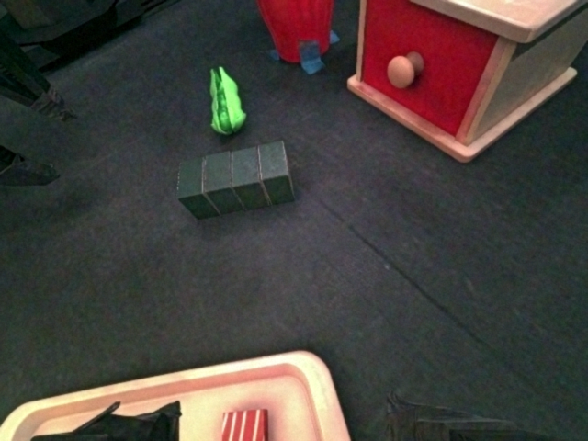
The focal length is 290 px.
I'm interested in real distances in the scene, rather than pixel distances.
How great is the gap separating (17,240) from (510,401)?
1.361 feet

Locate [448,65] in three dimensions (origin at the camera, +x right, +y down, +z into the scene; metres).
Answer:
(0.114, -0.114, 0.216)

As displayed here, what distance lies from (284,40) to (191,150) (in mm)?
160

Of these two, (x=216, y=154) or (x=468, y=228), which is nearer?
(x=468, y=228)

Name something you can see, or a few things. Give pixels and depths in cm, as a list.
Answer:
- green block [188, 195]: 22.8 cm

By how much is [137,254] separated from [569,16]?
35.8cm

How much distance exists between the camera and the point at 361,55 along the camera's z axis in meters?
0.281

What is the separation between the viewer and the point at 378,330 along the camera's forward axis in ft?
0.640

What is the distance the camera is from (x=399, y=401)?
71 millimetres

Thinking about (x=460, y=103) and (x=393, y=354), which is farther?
(x=460, y=103)

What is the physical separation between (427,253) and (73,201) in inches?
13.20

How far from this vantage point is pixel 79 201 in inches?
11.67

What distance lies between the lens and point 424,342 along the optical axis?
0.187 metres

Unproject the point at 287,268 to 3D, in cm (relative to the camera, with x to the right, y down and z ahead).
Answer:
(-0.5, 3.7, 22.6)

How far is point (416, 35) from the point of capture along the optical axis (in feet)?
0.730

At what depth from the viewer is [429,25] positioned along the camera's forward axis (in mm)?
209

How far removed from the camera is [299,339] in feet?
0.655

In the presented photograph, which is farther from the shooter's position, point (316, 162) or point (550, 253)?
point (316, 162)
